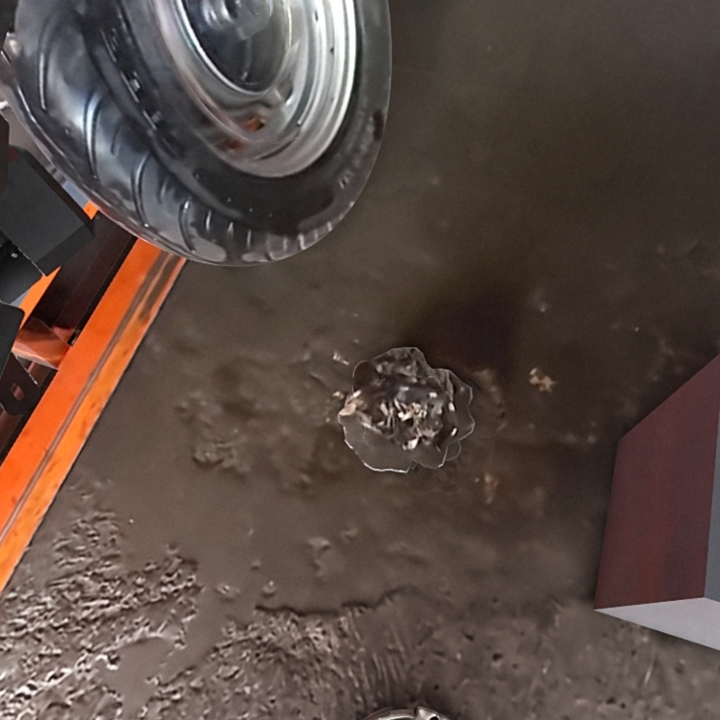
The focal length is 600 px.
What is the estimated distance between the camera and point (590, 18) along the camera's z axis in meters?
0.730

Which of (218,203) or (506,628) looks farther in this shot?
(506,628)

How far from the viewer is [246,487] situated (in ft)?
1.698

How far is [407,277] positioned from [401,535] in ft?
0.820

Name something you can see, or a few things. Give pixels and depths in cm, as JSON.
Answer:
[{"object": "dark metal scrap", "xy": [400, 391], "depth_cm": 50.5}]

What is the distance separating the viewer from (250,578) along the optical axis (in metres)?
0.485

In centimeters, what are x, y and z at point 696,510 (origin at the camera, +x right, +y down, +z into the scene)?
(18.4, 8.2, 32.6)

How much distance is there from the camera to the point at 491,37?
72.7 centimetres

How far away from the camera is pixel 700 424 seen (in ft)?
1.152

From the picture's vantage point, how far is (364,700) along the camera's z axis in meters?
0.443

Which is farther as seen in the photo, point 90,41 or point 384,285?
point 384,285

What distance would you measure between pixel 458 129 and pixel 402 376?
326 millimetres

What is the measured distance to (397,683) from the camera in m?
0.447

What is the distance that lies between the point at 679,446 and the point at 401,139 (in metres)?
0.448

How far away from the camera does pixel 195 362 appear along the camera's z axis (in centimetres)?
57.0

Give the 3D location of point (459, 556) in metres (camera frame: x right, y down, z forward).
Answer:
(0.080, 0.159, 0.482)

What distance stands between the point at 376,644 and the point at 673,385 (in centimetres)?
33.7

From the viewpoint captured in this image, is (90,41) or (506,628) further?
(506,628)
